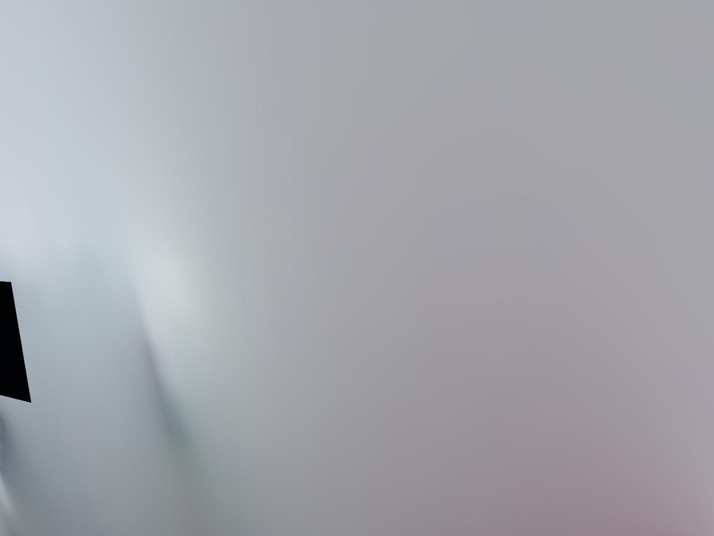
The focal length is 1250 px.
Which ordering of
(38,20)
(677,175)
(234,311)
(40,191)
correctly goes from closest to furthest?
(677,175) < (234,311) < (38,20) < (40,191)

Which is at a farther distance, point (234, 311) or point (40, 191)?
point (40, 191)

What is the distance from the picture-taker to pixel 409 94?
132 mm

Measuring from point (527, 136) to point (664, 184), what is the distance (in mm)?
17

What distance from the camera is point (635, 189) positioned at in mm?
109

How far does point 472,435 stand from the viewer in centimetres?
14.0

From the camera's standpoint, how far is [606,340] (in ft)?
0.387

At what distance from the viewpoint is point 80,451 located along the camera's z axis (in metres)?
0.255

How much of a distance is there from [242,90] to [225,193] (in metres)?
0.017

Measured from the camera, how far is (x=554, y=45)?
11.2 cm

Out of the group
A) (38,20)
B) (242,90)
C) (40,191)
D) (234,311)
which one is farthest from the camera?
(40,191)

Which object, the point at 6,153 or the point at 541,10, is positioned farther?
the point at 6,153

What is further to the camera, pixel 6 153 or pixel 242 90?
pixel 6 153

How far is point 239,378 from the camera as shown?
0.184 metres

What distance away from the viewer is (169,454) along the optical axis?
21.6 cm

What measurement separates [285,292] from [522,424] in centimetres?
4.5

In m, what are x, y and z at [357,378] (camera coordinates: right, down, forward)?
(0.000, 0.014, 0.157)

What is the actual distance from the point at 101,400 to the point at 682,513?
14.3 cm

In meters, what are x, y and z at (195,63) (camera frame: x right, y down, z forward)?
(-0.022, -0.027, 0.168)

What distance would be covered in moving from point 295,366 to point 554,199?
61mm

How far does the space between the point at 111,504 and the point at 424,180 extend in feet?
0.457

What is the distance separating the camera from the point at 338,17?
0.138m

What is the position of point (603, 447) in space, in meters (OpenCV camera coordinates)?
(0.024, 0.018, 0.123)
